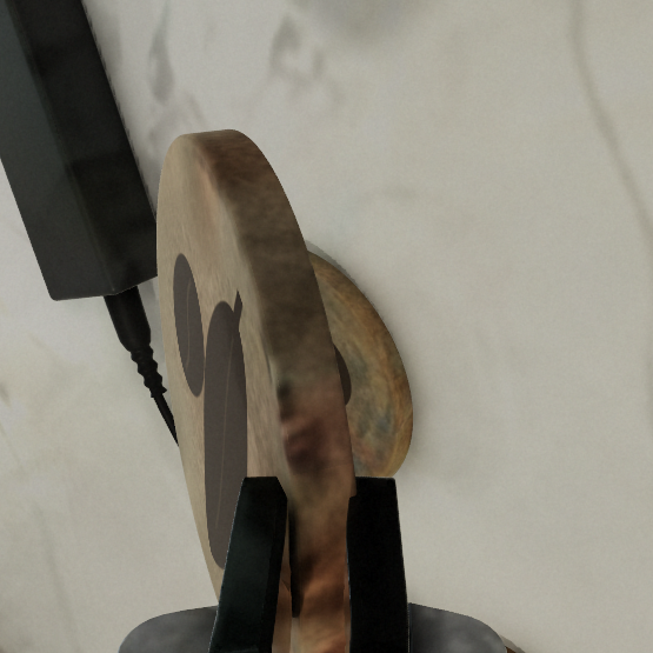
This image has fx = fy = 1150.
1. the depth at the black power adapter seen at (31, 121)?
(1) 19.5 cm
(2) 92.9 cm
(3) 202.8 cm
(4) 42.5 cm
(4)
2. the depth at point (444, 465)?
(1) 10.7 cm
(2) 39.1 cm
(3) 16.5 cm
(4) 25.4 cm
(2)
3. the depth at point (281, 326)?
(1) 11.1 cm
(2) 16.2 cm
(3) 34.5 cm
(4) 23.6 cm
(2)
4. the depth at point (220, 431)?
(1) 36.6 cm
(2) 20.4 cm
(2)
5. the depth at point (411, 513)?
(1) 26.8 cm
(2) 41.1 cm
(2)
